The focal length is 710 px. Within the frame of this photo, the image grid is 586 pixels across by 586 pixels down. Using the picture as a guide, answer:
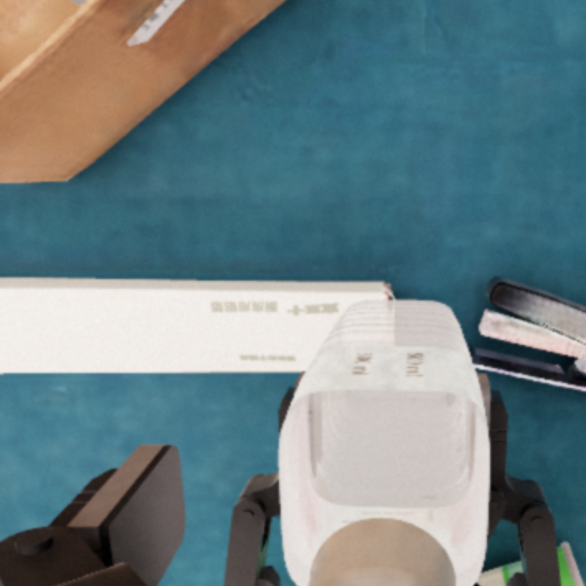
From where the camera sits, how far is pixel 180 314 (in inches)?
16.02

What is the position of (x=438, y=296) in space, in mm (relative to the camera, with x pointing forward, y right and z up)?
(423, 89, -3)

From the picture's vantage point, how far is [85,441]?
47.9 cm

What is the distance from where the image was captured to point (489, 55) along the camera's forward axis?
39.7 centimetres

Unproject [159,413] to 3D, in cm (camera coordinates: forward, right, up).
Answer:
(46.7, -8.5, -8.0)

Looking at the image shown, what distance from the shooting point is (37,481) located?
0.49m

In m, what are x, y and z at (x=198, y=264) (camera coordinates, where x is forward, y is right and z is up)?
(0.446, -0.055, 0.015)

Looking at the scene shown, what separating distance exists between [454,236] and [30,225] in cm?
25.6

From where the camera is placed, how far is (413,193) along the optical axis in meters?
0.42

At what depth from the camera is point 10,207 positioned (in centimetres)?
45.9

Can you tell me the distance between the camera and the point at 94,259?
45.6 cm

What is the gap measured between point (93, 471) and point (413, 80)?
0.32 meters

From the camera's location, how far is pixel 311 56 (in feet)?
1.36

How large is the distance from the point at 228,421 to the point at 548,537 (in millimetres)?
256

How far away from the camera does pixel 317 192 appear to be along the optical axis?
0.43 meters
